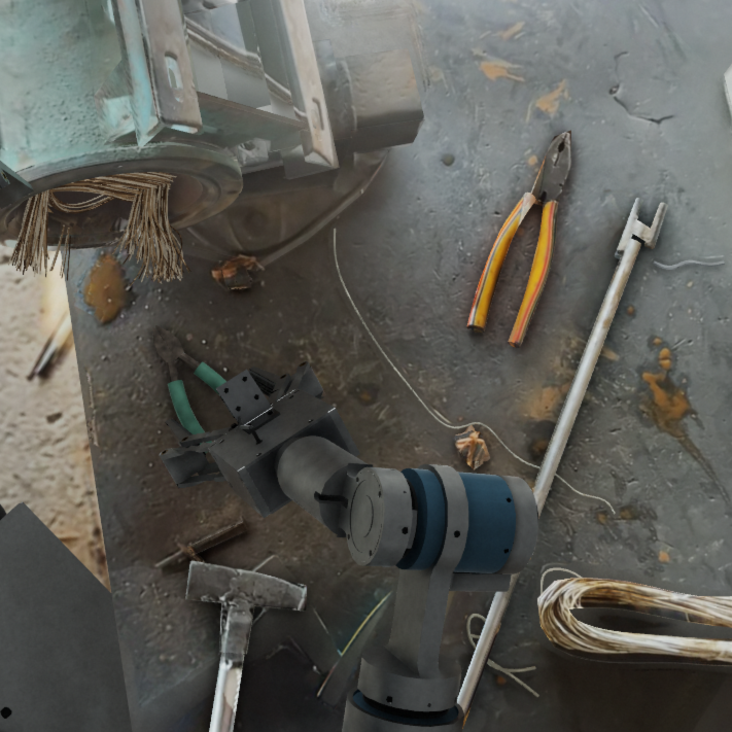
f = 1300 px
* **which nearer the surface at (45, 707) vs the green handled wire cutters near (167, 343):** the green handled wire cutters near (167, 343)
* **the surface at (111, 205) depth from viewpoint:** 1.017 m
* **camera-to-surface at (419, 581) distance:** 0.780 m
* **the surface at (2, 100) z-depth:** 0.899 m
